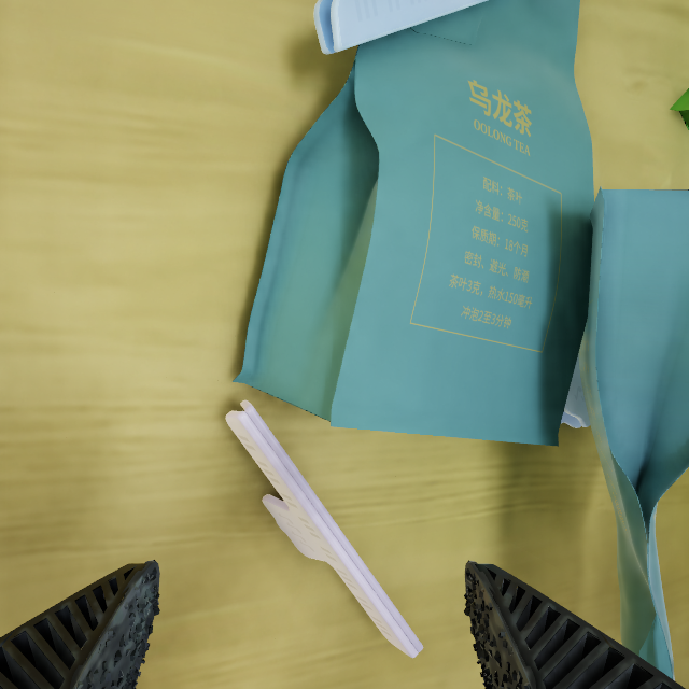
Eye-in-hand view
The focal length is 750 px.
1. What's the horizontal offset of the lilac bag clip seen at (308, 522) from the tool tip in this view?
Left by 1.0 centimeters
2. Is the gripper pointing at pixel (403, 361) tightly enough, meaning within 2.7 centimeters? Answer yes or no.
No
3. To center pixel (389, 216) on the gripper's axis, what sideways and vertical motion is required?
Right by 2.2 centimeters, up by 0.9 centimeters
4. Quick check: fingertips to the lilac bag clip seen at (308, 522), along the approach axis, how far?
14.0 centimeters
5. does the gripper's pointing line pass within 3.4 centimeters of pixel (327, 22)
Answer yes or no.
No
6. Is the teal tea bag pouch seen at (406, 328) leftward or rightward of the gripper?
Right
